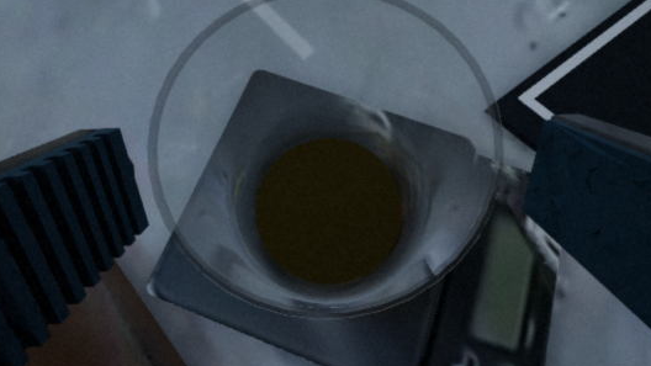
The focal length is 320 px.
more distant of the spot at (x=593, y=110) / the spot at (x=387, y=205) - the spot at (x=593, y=110)
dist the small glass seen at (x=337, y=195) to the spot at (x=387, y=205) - 2 centimeters
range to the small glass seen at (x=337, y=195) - 15 centimeters
